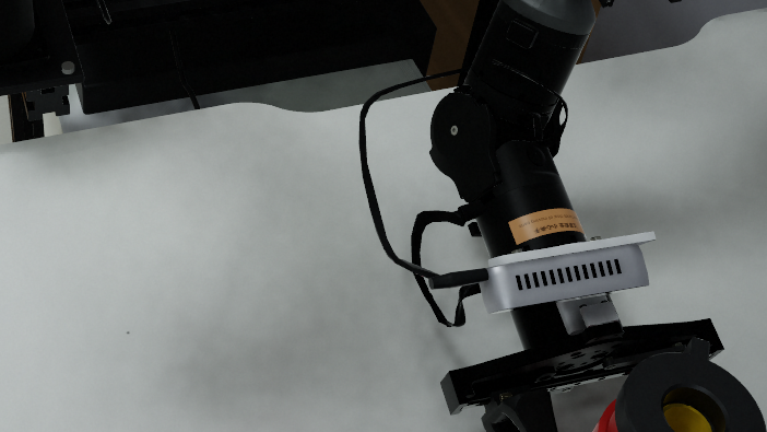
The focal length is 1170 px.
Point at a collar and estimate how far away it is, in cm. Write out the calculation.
Position in the image: (740, 407)
Opposite edges: (615, 404), (757, 404)
Apparent size = 757 - 615 = 142 px
True size ≈ 6.8 cm
Distance from the camera = focal length · true size / apparent size = 1170 · 6.8 / 142 = 56.0 cm
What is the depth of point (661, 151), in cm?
86.2
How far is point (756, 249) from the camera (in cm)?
79.8
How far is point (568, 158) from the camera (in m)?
0.851
